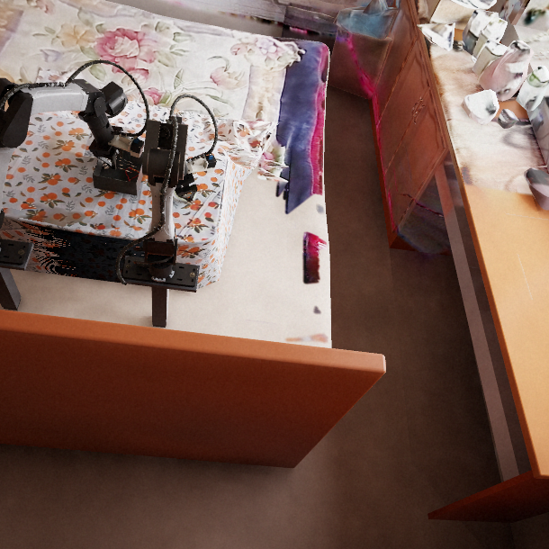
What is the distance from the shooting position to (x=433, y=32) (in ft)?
7.999

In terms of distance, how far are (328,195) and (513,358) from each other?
4.939ft

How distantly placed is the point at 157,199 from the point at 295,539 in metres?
1.363

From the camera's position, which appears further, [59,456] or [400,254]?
[400,254]

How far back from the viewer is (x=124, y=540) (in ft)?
5.887

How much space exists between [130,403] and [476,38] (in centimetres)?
215.5

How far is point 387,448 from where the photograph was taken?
7.049 feet

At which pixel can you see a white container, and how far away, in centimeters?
[541, 76], 211.2 centimeters

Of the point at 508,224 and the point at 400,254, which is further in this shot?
the point at 400,254

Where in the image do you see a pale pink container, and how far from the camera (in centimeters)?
(510,69), 216.4 centimeters

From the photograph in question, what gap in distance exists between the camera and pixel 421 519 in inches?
79.57

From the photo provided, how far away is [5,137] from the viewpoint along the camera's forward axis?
1.168 m

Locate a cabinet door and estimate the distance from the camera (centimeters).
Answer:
[413, 170], 247.9 centimeters

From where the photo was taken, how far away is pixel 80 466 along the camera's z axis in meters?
1.894

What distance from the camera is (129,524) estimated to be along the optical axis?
182.4 cm

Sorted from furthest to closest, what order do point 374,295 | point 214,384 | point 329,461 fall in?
point 374,295
point 329,461
point 214,384

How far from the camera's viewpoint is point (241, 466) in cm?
200.1

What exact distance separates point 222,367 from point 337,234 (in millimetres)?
1606

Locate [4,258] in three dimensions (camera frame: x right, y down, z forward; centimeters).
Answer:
(-71.8, -4.2, 139.2)

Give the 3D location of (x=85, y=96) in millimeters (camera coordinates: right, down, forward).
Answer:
(-473, -444, 1314)
